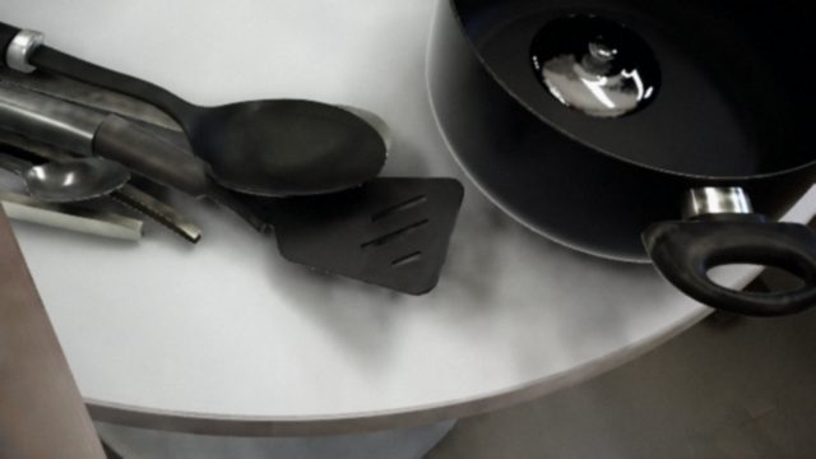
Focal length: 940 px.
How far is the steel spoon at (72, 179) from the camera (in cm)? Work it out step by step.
True size ≈ 5.9 cm
Endpoints: (21, 179), (128, 181)
Size in pixels = sqrt((128 - 21)^2 + (181 - 179)^2) = 107 px
Distance from the camera = focal length * true size / size in pixels = 940 * 5.9 / 107 = 51.8 cm
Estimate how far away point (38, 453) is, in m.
0.075
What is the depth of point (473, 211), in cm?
54.0
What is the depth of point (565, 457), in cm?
124.0
